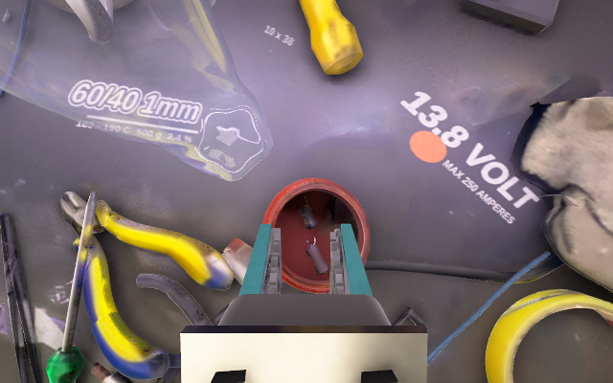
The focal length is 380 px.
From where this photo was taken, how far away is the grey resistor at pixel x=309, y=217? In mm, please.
Approximately 207 millimetres
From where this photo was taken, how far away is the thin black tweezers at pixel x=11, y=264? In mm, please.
Approximately 229 millimetres
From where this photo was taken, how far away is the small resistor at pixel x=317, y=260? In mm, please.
Approximately 205 millimetres
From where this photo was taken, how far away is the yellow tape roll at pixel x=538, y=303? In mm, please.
Approximately 214 millimetres
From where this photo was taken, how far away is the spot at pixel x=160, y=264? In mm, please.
Approximately 233 millimetres
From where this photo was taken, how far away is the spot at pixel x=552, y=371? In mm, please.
Approximately 225 millimetres
